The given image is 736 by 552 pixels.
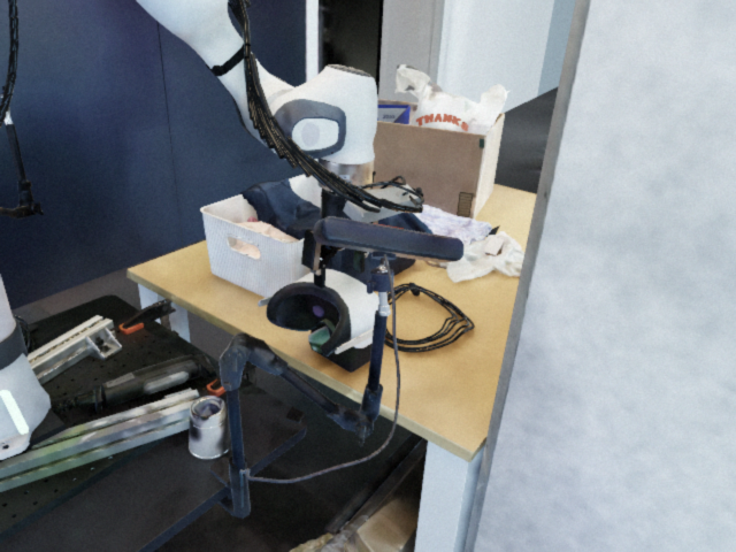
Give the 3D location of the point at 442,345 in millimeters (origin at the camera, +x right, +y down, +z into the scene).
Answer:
(142, 133, 1062)

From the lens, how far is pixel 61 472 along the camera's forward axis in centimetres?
75.3

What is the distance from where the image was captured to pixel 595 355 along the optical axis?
0.677m

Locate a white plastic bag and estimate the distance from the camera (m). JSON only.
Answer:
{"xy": [441, 116], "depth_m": 1.604}

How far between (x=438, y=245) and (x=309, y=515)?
4.232ft

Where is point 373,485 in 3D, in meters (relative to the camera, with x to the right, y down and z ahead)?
(0.012, 0.504, 1.334)

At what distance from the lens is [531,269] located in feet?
2.270

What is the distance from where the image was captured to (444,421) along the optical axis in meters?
0.899

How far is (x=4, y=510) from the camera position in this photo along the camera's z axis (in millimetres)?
696

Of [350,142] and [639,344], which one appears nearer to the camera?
[639,344]

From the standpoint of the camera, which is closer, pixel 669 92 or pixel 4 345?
pixel 669 92

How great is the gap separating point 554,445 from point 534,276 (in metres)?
0.246

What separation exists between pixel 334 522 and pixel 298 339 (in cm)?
45.3

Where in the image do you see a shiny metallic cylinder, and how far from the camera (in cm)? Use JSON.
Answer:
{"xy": [202, 435], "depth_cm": 78.7}

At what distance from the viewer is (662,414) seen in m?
0.652

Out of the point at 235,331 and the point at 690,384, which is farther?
the point at 235,331

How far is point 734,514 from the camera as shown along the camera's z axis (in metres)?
0.643

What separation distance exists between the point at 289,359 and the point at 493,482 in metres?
0.422

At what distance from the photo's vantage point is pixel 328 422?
2009 mm
